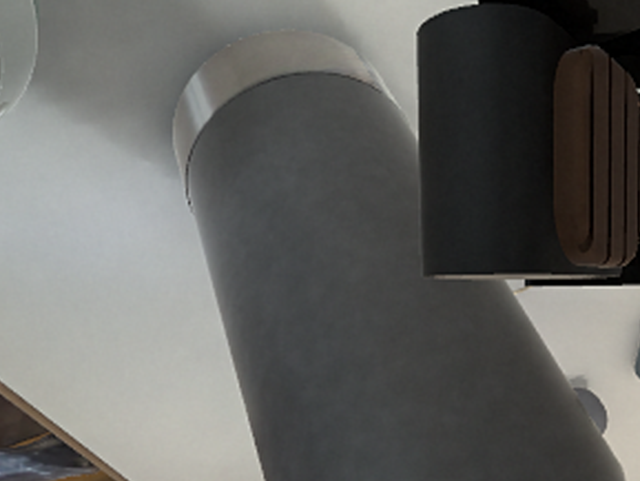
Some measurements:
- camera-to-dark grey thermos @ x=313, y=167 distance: 194 millimeters
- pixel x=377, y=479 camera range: 125 millimeters
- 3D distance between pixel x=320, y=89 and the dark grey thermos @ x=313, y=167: 41 millimeters
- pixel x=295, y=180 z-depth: 193 millimeters
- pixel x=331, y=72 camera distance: 233 millimeters
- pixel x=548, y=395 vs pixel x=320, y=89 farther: pixel x=320, y=89
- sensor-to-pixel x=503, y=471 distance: 117 millimeters
